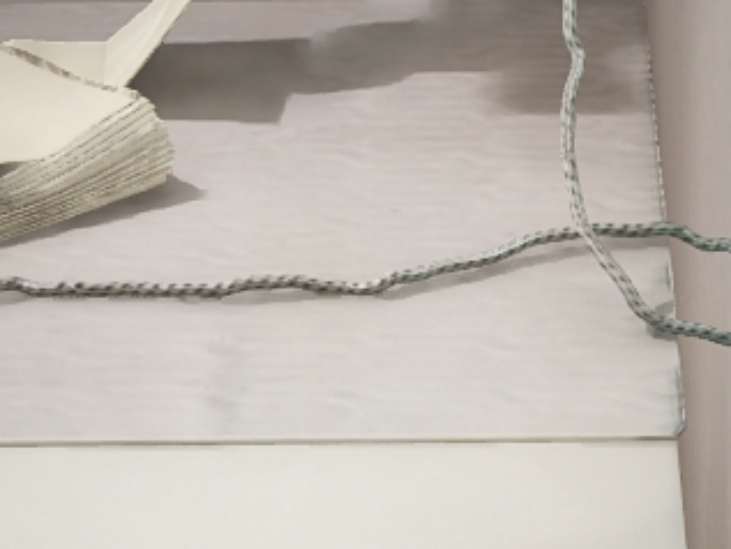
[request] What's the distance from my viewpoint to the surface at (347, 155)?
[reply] It's roughly 2.70 m from the lens.
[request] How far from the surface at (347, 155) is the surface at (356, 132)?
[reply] ~0.03 m
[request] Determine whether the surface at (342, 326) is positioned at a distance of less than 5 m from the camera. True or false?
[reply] true
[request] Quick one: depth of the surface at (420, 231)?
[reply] About 2.60 m from the camera.
